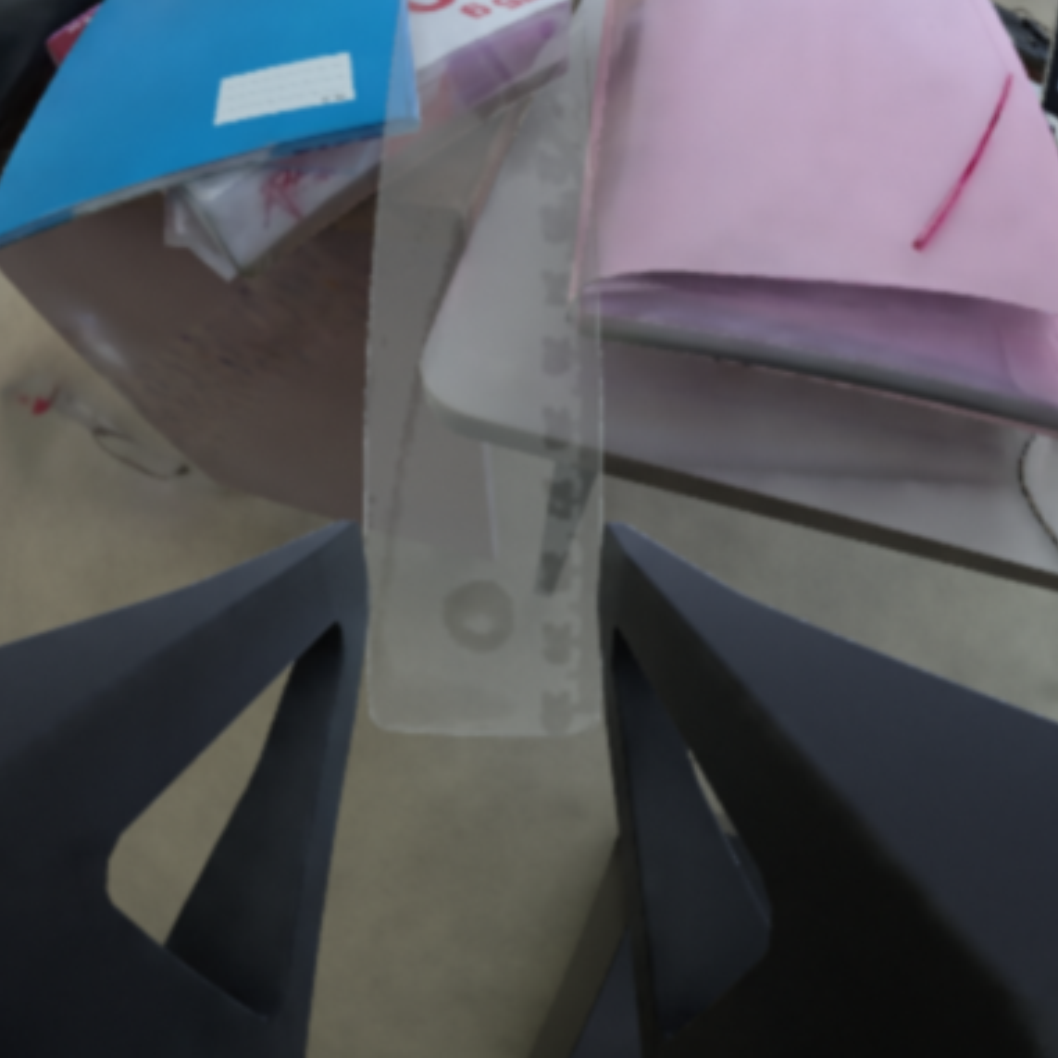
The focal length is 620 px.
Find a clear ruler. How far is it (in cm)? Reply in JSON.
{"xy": [479, 537], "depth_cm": 8.5}
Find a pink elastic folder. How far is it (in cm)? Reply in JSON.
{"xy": [876, 145], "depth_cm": 18.4}
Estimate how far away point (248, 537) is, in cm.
96.2
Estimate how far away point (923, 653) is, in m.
0.883
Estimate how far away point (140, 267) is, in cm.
37.9
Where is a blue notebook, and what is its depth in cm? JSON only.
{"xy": [254, 70], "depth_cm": 21.6}
